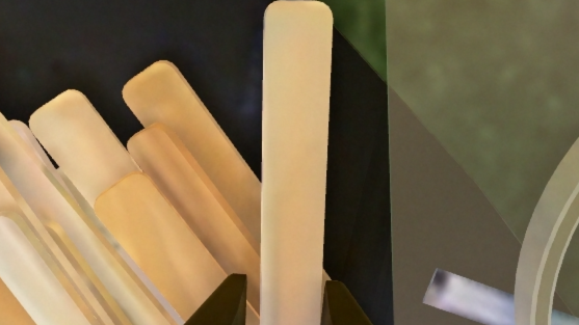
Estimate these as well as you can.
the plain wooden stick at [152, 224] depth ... 113 millimeters.
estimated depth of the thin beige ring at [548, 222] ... 102 millimeters.
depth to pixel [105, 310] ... 116 millimeters.
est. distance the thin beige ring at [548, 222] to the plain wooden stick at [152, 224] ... 66 millimeters.
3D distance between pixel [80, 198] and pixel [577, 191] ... 84 millimeters.
